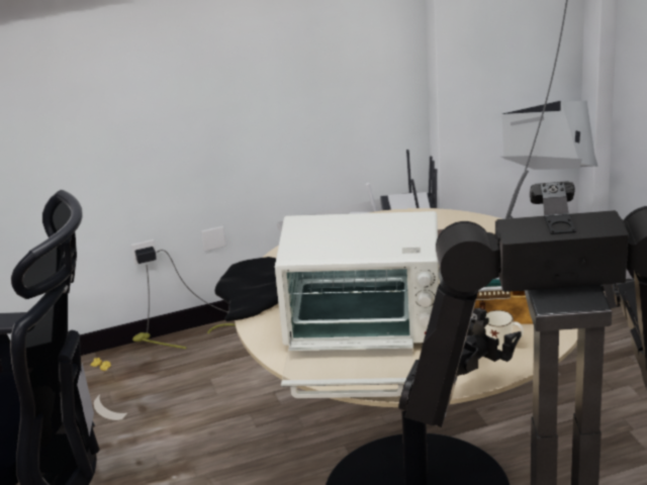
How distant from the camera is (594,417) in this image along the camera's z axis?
2.737m

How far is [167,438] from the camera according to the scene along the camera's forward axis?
14.180ft

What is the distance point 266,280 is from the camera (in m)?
3.690

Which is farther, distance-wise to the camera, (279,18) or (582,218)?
(279,18)

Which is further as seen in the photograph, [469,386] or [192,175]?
[192,175]

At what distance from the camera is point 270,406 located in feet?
14.543

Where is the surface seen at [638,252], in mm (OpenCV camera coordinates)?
(658, 20, 2651)

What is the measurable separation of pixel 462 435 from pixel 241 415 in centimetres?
77.0

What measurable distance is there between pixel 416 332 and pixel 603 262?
808mm

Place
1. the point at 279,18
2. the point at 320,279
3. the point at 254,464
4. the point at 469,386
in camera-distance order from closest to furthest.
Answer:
the point at 469,386 < the point at 320,279 < the point at 254,464 < the point at 279,18

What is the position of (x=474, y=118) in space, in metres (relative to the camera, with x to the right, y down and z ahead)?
(0.572, -0.469, 4.803)

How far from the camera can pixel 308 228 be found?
3426 mm

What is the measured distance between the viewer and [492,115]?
482.4 cm

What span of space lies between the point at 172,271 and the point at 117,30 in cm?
96.7

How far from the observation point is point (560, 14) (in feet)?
15.482

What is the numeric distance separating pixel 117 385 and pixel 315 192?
103.1 cm

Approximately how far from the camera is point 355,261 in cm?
326.0
